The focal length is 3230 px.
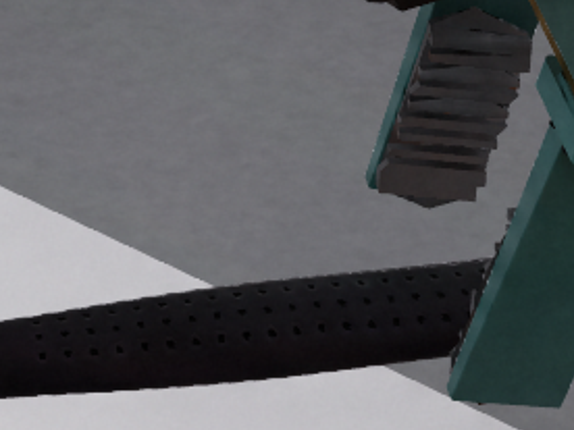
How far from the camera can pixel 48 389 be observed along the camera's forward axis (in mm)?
705

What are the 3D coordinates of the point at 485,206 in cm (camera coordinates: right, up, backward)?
(15.0, 0.6, -243.6)

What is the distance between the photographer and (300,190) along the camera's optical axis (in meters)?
2.459

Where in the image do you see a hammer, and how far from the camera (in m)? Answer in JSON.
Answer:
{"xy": [435, 302], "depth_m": 0.716}

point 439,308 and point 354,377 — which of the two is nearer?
point 439,308

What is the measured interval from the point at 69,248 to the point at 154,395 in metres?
0.087

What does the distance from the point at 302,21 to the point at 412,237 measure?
332mm

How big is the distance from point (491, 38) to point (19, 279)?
0.389m

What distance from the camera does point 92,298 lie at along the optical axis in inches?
40.64

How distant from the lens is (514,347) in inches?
25.27

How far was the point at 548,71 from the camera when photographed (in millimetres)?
601

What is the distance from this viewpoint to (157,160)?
2497mm

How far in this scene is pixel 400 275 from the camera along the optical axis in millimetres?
722

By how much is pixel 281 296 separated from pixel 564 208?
11.1cm

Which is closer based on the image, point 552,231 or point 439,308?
point 552,231

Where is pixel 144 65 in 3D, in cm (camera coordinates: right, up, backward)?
(-11.5, 12.1, -261.8)

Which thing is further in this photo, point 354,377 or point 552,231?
point 354,377

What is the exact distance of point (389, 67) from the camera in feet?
8.557
